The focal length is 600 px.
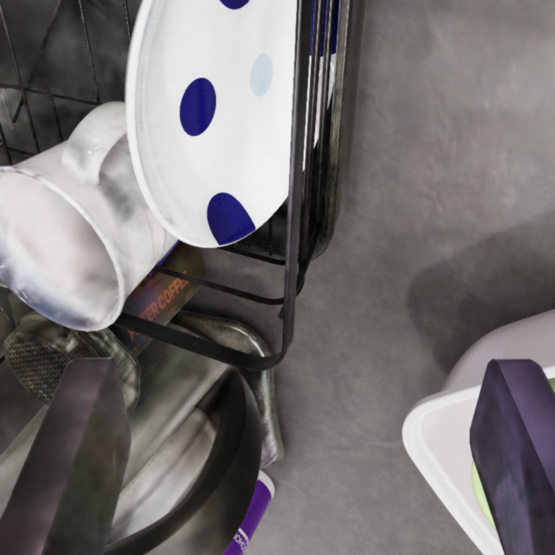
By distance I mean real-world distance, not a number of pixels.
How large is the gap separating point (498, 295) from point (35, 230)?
0.888ft

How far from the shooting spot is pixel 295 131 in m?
0.214

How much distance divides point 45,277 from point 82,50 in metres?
0.151

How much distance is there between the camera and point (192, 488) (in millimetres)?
349

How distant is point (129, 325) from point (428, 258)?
182 millimetres

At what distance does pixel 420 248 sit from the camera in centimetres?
36.5

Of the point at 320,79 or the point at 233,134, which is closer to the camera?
the point at 233,134

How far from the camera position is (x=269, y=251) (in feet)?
1.161

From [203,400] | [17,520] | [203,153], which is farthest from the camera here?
[203,400]

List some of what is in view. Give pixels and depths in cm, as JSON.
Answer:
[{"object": "black dish rack", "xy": [192, 342], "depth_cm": 31.4}]

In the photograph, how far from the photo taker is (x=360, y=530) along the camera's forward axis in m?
0.555

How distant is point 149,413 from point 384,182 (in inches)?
8.67

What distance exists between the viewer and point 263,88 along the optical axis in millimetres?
275

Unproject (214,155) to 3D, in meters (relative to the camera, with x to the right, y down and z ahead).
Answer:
(-0.027, -0.053, 0.262)

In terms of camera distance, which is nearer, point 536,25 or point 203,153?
point 203,153

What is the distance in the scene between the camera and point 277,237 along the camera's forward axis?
0.366 meters

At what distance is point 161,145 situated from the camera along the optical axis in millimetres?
229

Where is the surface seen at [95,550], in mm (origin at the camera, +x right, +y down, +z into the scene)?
(-25, 38, 84)
